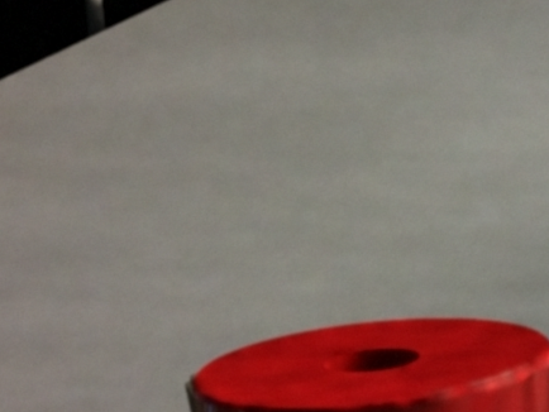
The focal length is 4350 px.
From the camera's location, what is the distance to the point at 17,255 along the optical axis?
770 mm

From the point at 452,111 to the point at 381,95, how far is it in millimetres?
32

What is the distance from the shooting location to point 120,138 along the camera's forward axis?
2.882ft

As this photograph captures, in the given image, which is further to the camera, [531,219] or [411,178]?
[411,178]

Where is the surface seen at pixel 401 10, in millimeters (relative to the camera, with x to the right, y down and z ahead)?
(29, -45, 1009)

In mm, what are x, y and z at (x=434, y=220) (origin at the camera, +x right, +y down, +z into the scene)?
(28, 3, 761)

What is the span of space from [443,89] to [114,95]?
3.08 inches

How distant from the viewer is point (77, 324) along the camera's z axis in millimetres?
708

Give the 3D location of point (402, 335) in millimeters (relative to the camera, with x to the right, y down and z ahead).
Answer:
(15, 15, 518)

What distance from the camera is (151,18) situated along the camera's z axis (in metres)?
1.039

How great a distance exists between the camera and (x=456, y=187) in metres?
0.789

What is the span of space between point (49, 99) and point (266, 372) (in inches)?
17.09

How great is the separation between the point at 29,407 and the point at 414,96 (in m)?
0.251

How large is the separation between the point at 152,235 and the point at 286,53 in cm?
19.5

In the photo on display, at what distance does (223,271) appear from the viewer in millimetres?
738

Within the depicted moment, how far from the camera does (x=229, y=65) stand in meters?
0.957

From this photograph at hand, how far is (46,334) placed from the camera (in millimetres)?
703

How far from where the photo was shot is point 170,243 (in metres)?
0.766

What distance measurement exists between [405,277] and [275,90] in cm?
20.4
